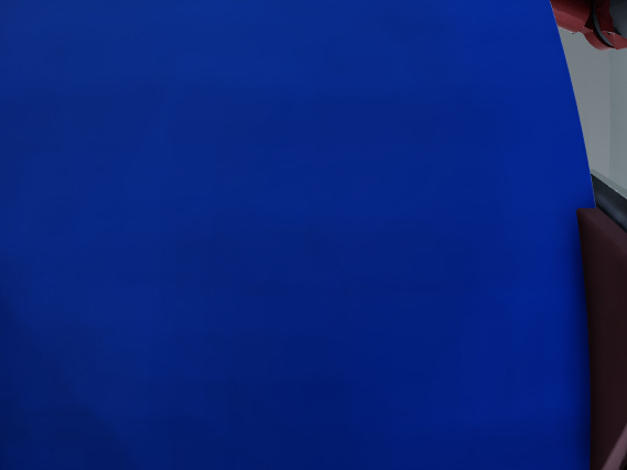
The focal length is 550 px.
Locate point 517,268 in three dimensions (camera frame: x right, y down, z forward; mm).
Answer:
(20, 3, 50)

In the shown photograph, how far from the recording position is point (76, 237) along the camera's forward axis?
4.8 centimetres

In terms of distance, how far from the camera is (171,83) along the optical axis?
5.3cm

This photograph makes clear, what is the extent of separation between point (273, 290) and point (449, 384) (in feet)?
0.059

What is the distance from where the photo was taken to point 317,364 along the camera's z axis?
0.154 feet

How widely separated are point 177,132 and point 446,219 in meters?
0.027

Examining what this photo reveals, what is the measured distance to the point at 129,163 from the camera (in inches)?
1.98

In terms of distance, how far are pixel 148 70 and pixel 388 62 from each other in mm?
25

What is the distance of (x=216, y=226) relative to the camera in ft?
0.162

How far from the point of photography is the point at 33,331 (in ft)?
0.150

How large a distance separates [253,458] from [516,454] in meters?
0.024

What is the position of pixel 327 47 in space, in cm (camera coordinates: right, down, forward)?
(0.2, -2.0, 5.5)

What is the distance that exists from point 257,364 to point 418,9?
4.2 centimetres

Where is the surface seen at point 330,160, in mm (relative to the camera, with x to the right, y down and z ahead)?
(2, -7, 52)

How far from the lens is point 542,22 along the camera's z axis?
0.191 ft

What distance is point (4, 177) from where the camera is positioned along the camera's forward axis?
0.049 m

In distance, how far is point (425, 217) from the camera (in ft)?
0.167
